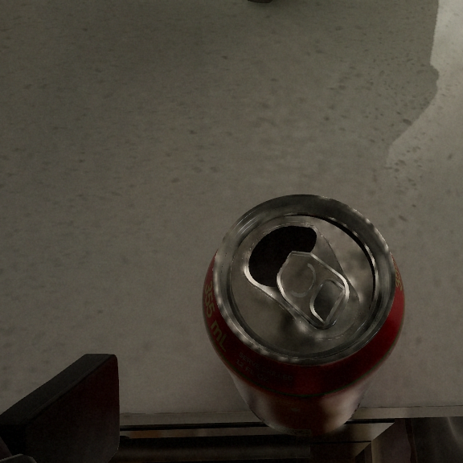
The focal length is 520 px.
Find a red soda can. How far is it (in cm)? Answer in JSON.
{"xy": [276, 330], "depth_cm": 14.7}
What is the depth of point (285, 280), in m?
0.151
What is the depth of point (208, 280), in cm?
16.2
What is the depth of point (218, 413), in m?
0.254
